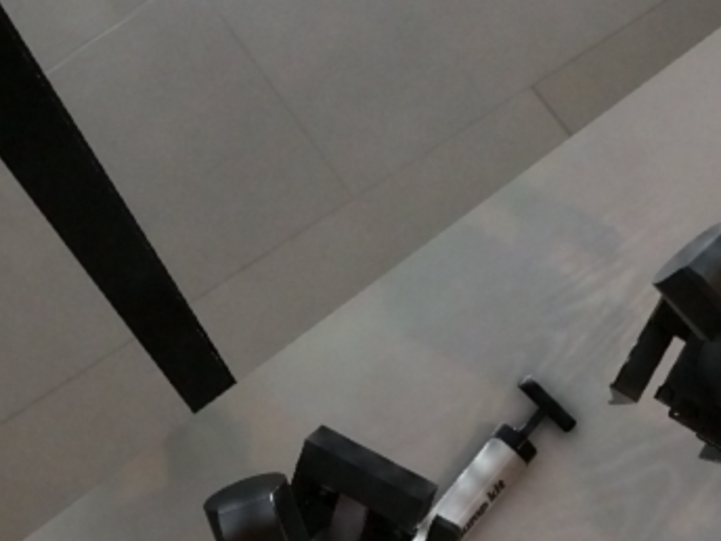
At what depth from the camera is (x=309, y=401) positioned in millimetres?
1352

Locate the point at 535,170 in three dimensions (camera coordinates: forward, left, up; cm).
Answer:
(140.6, -15.4, 8.8)

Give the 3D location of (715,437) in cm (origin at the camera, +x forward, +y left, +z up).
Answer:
(104.6, -23.4, -11.0)

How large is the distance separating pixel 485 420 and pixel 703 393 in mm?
315

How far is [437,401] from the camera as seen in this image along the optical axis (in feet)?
4.393

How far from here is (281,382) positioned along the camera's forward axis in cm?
136.1

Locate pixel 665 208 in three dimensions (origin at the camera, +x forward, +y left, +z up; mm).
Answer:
(1379, -264, 53)

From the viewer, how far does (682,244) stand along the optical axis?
4.479 ft

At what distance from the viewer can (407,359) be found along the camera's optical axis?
1356 millimetres

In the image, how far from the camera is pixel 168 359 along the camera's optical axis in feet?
4.823

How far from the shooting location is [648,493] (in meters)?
1.291

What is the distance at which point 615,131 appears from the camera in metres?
1.411

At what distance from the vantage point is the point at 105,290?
128.9cm
